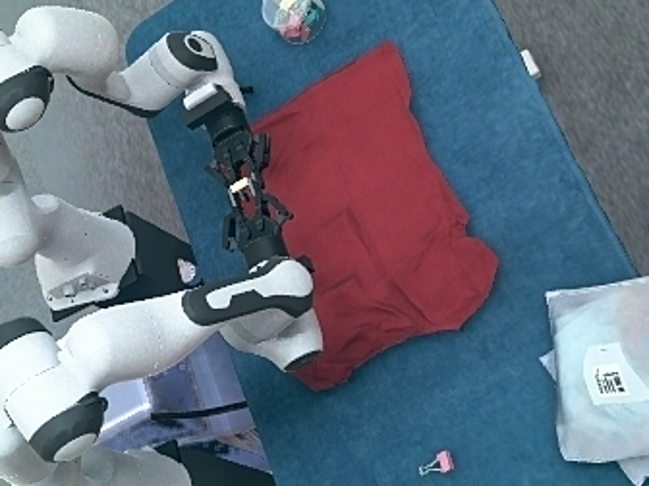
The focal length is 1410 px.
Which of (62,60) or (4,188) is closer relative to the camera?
(62,60)

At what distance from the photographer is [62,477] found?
7.244ft

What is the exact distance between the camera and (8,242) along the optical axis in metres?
2.384

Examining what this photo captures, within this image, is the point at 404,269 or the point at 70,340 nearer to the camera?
the point at 70,340

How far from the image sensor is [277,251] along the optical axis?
7.606ft

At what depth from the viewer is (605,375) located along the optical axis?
2.176 meters

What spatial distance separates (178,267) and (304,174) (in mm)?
413

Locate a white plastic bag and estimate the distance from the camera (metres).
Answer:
[626, 409], 2.161 metres

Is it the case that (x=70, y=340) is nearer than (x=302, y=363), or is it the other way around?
(x=70, y=340)

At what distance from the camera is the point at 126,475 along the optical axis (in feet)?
7.749

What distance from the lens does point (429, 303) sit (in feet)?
7.893

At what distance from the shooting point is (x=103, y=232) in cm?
266.0

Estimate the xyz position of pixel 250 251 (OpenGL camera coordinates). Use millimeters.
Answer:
(-123, -14, -2327)

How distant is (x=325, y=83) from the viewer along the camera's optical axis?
263.6 cm

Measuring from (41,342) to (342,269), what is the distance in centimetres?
70.0

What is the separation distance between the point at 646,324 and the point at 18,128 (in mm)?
1017

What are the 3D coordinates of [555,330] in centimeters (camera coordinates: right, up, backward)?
(37.1, -14.1, -227.4)

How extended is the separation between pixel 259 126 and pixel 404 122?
30.0 centimetres
